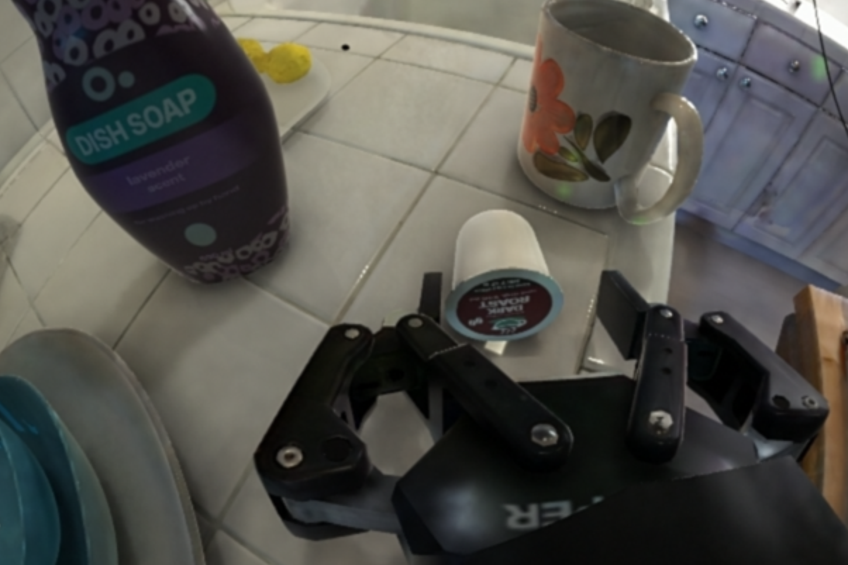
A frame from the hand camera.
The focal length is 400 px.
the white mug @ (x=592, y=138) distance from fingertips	8.2 centimeters
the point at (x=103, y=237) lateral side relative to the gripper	Left
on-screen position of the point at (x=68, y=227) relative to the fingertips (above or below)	Above
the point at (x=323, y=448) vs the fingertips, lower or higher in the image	Lower
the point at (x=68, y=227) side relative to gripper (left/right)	Left
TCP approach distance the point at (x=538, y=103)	5.6 centimeters
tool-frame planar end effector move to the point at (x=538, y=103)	1.7 centimeters to the right; 7.7 centimeters up
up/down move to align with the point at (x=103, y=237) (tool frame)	0.7 centimeters up
